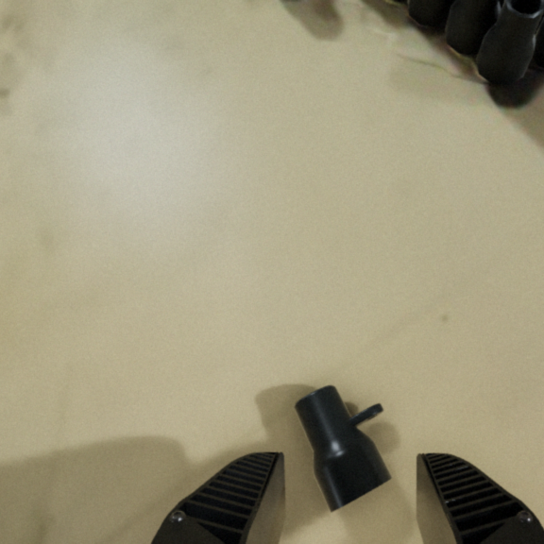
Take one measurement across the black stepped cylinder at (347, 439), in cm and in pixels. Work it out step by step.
Physical size ~ 4.2 cm
Endpoints: (331, 385), (364, 494)
Apparent size = sqrt((364 - 331)**2 + (494 - 385)**2) = 114 px
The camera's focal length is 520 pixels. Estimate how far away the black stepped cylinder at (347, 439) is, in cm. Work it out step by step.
Distance from the camera = focal length * physical size / apparent size = 520 * 4.2 / 114 = 19.2 cm
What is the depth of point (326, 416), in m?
0.197
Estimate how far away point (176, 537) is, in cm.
12.6
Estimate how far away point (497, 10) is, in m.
0.255
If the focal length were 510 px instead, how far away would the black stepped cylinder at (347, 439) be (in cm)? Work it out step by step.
Distance from the camera = focal length * physical size / apparent size = 510 * 4.2 / 114 = 18.8 cm
